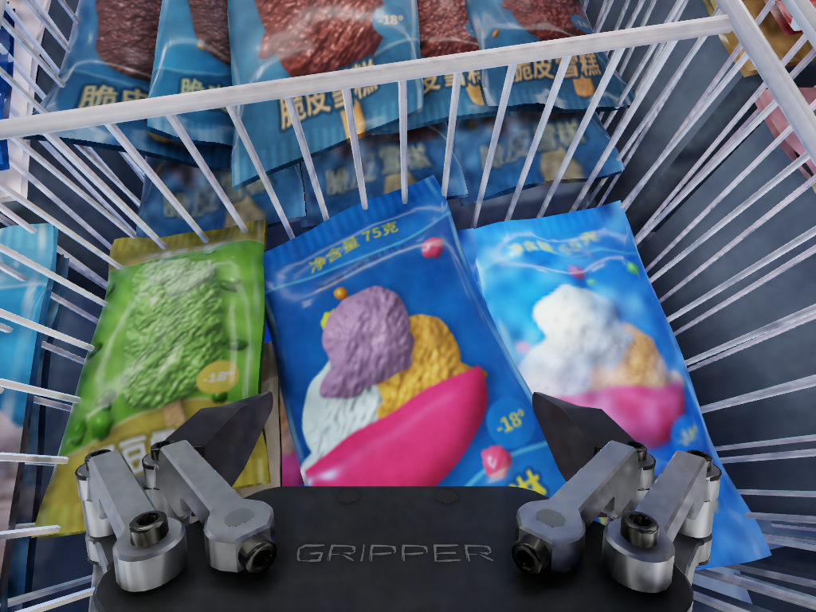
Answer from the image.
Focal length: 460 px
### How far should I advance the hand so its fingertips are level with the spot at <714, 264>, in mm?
60 millimetres

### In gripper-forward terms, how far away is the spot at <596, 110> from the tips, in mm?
75 millimetres

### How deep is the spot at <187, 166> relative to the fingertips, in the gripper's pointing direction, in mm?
69 millimetres

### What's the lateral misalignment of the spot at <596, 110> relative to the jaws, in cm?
10.1 centimetres right

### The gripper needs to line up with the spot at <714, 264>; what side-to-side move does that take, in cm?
16.2 centimetres right

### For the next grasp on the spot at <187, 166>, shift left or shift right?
Left

